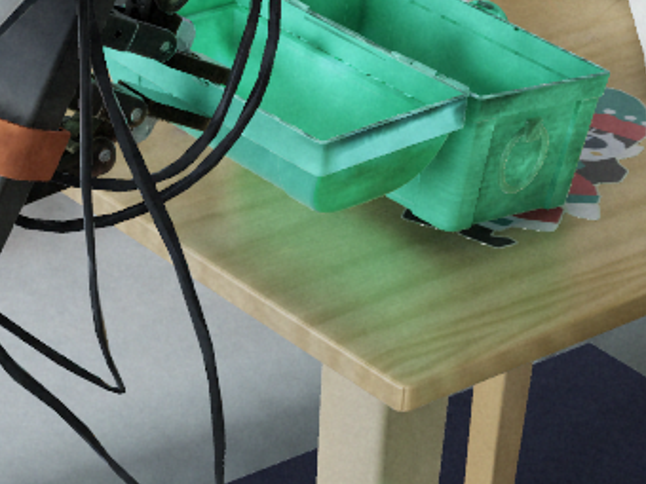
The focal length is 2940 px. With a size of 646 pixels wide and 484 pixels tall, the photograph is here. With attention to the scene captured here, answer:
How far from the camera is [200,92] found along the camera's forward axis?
1123 mm

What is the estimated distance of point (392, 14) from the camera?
1.255 metres

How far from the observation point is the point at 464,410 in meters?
2.069

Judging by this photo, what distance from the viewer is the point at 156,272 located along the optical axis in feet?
7.153

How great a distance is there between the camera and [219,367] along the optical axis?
2.078m

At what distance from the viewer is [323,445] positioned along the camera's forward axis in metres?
1.168

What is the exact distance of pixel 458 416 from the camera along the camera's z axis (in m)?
2.062

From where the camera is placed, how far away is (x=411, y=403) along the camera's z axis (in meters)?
1.074

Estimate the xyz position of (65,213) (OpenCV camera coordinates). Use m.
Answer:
(-0.197, -0.022, 2.245)

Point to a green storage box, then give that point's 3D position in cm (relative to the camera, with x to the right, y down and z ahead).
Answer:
(475,124), at (5.8, -4.5, 113.5)
